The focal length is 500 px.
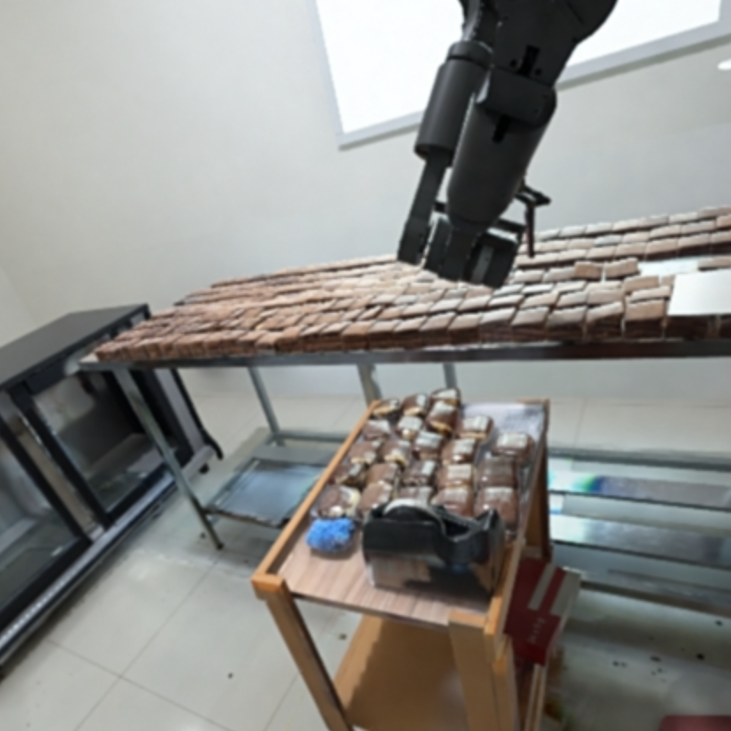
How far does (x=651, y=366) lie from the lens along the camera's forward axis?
213.8 centimetres

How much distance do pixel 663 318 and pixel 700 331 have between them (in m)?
0.05

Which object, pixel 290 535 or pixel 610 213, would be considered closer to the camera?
pixel 290 535

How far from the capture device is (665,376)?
213.3cm

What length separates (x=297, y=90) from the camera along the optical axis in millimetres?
2249

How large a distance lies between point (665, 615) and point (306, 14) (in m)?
2.32

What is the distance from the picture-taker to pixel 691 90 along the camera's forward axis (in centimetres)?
176.8

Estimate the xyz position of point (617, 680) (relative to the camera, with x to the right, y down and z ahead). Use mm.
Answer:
(601, 773, 1138)

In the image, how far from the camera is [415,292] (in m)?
1.25

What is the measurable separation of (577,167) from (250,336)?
4.503 feet

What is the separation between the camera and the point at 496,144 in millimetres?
508

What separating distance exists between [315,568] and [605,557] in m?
1.14

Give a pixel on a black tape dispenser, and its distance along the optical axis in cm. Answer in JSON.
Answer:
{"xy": [412, 550], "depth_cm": 61.8}

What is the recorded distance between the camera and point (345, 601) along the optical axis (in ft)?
2.11

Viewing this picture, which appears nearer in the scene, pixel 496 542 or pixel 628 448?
pixel 496 542

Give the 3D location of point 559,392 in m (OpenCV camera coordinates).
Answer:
(0.850, 0.171, 2.341)

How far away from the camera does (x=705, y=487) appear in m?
1.40

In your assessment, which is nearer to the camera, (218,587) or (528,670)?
(528,670)
